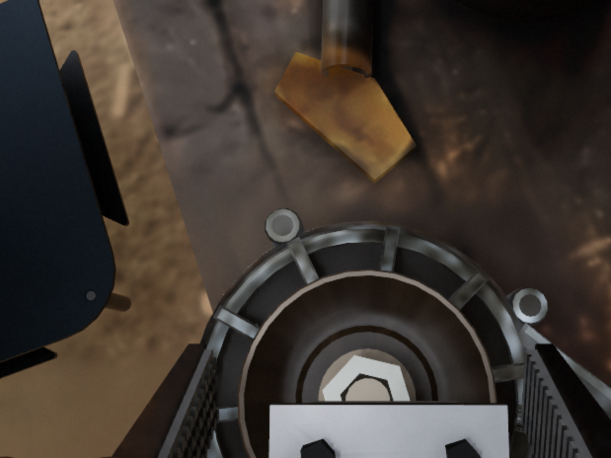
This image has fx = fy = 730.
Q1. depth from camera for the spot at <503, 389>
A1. ~25.2 centimetres

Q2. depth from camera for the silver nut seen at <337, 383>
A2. ~19.8 centimetres

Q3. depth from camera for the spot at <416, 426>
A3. ~8.3 centimetres

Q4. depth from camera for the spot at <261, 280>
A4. ~26.0 centimetres

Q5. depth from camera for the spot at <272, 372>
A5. ~21.9 centimetres

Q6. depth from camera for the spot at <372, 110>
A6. ~32.5 centimetres

